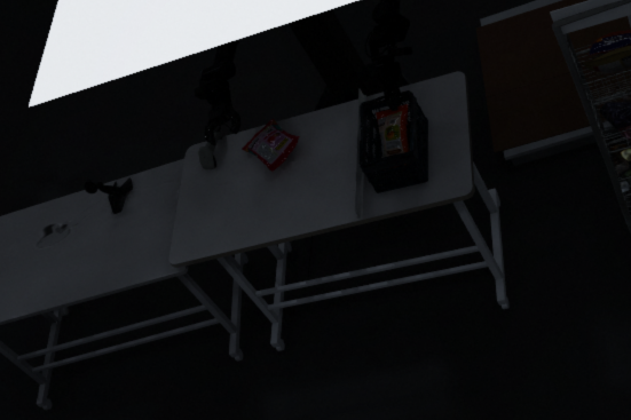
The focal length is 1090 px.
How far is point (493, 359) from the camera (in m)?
4.162
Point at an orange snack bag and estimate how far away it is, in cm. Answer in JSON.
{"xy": [389, 133], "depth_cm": 384.9}
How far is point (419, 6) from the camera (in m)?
5.652
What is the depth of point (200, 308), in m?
4.559
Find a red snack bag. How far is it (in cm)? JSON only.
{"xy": [276, 139], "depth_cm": 423.7}
